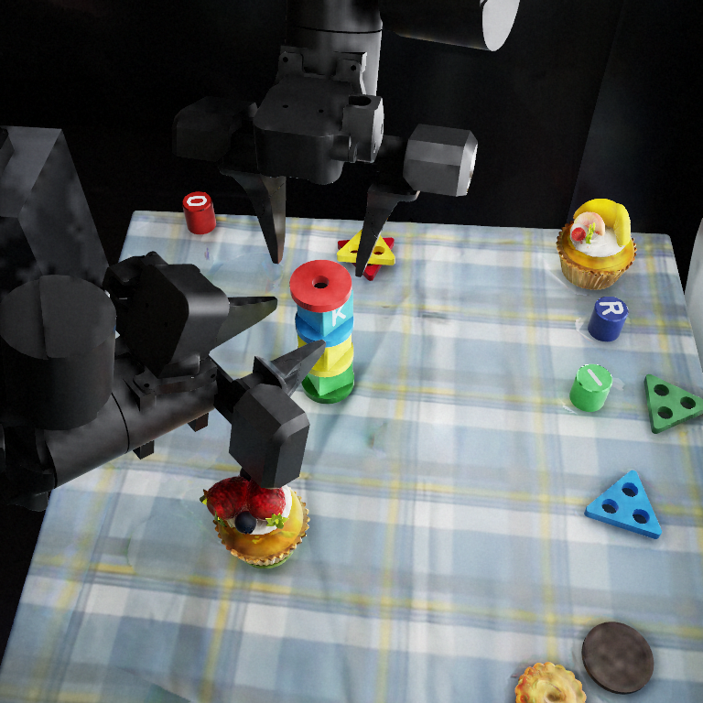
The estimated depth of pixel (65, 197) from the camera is 907mm.
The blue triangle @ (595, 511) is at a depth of 591mm.
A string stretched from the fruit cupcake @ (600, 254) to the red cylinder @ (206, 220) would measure 359mm.
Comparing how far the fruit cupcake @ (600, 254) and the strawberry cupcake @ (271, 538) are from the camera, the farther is the fruit cupcake.
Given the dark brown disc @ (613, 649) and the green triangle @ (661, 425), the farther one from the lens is the green triangle.
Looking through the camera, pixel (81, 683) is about 528mm away.
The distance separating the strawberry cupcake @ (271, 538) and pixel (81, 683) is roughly 153mm.
